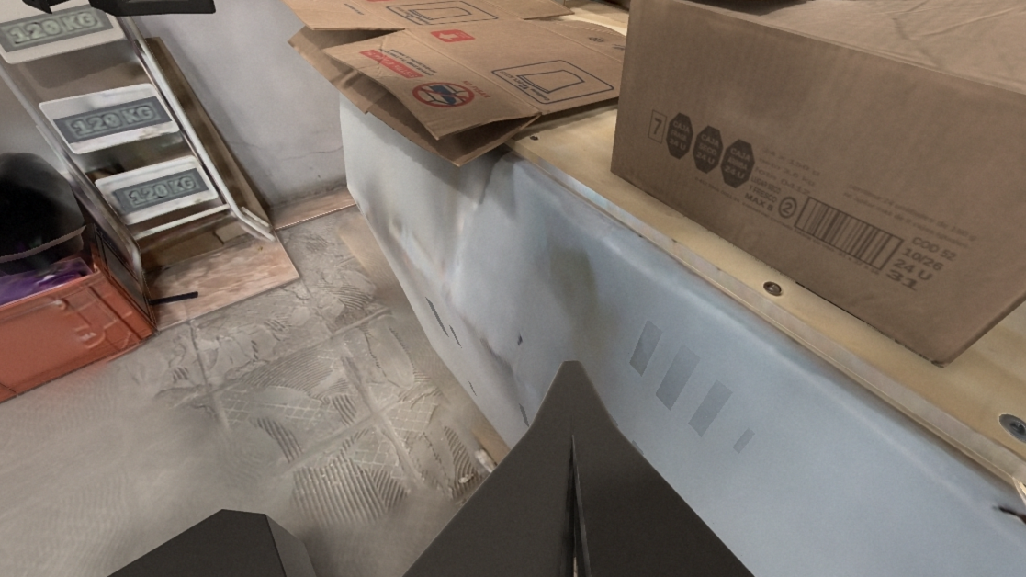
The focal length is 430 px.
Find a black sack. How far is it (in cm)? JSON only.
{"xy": [30, 220], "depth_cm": 103.4}
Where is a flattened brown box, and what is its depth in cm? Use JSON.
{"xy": [409, 44], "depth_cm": 60.5}
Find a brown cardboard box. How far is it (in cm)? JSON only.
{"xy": [925, 163], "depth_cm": 24.2}
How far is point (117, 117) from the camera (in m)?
1.314
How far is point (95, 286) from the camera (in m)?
1.232
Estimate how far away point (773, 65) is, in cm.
28.0
